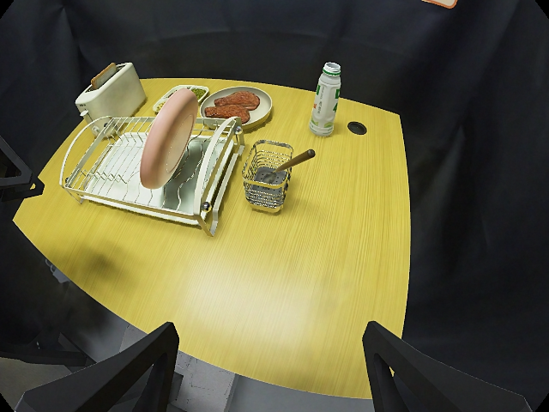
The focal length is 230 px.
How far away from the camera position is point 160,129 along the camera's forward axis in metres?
0.30

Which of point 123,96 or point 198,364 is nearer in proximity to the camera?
point 123,96

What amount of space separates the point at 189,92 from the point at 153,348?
15.47 inches

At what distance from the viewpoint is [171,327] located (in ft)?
0.28

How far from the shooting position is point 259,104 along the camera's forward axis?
643 mm

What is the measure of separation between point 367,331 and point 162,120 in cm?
35.4

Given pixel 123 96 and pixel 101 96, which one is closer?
pixel 101 96

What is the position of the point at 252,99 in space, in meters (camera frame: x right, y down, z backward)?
(-0.066, -0.319, -0.637)

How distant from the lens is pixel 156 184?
36.9 centimetres

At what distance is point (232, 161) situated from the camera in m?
0.51

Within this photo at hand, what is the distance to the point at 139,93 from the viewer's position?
0.64 meters

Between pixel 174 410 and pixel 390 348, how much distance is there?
0.94 meters

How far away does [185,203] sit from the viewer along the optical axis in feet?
1.50

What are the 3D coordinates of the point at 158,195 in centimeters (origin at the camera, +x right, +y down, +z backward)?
(-26.1, -2.4, -46.9)

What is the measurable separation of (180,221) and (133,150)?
0.992ft

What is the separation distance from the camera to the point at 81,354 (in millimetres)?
761

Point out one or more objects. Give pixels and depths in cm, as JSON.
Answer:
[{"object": "pink plate", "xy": [181, 111], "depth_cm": 32.6}, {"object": "white green drink bottle", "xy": [324, 93], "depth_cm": 47.2}, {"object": "white divided dish", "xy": [170, 92], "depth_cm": 69.0}, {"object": "dish rack", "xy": [202, 205], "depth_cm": 37.5}, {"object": "metal wire basket", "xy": [276, 187], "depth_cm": 37.9}]

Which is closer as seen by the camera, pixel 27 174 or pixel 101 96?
pixel 27 174
